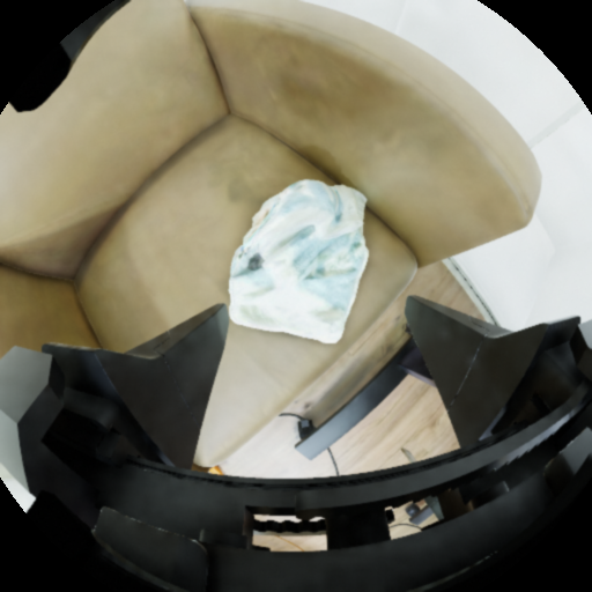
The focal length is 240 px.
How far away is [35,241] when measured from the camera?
240 mm

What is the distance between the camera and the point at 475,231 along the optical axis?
219 millimetres

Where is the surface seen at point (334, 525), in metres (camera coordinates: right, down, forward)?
(0.007, 0.041, 0.028)

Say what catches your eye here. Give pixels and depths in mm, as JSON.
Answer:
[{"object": "towel", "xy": [289, 285], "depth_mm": 309}]

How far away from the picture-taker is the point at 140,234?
1.183ft

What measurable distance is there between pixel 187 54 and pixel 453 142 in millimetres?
433

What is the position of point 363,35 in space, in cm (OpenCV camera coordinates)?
(7.2, -27.9, 13.7)

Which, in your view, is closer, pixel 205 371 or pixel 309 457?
pixel 205 371

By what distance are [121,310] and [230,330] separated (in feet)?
0.723

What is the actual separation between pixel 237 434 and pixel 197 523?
37.2cm

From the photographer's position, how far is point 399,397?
0.804 metres

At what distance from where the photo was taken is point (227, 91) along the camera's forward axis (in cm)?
36.3

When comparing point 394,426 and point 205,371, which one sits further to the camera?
point 394,426

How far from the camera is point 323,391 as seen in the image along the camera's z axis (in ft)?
2.641

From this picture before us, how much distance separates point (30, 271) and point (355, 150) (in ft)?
2.104

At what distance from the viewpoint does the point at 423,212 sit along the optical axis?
0.902ft

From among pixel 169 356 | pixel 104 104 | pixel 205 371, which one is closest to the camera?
pixel 169 356

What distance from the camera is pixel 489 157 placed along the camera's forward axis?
0.451 ft
